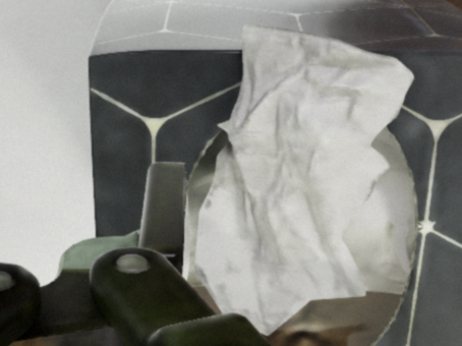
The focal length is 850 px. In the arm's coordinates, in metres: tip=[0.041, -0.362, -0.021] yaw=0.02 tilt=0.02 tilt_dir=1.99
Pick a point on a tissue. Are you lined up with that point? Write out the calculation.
Tissue: pixel (312, 102)
Where the gripper would land: (310, 133)
Gap right in the picture ≈ 0.000 m
Gap up in the picture ≈ 0.007 m
Picture right, in the arm's axes = (cos(yaw), sin(yaw)) = (cos(0.02), sin(0.02)) = (1.000, 0.020)
Picture up, in the arm's axes = (-sin(yaw), cos(yaw)) = (-0.020, 1.000)
Move = gap right × picture right + gap up × picture up = 0.000 × (1.000, 0.020) + 0.007 × (-0.020, 1.000) = (0.000, 0.007) m
Goal = tip + move = (0.041, -0.362) + (0.000, 0.007) = (0.041, -0.355) m
Distance to move = √(0.000² + 0.007²) = 0.007 m
Lined up (within 0.02 m)? 0.007 < 0.02, so yes
